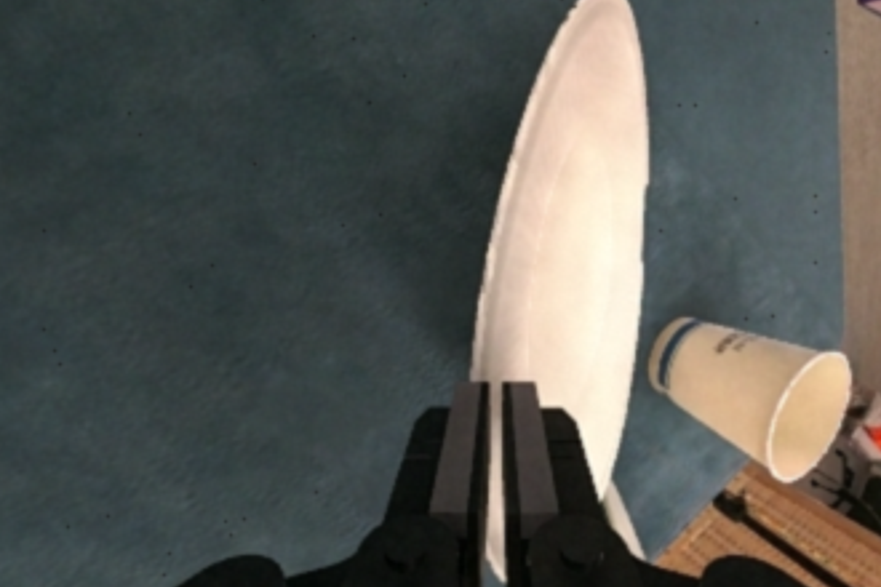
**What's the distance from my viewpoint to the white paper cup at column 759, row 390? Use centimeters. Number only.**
23.6

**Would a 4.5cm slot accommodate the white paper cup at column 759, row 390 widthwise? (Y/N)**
N.

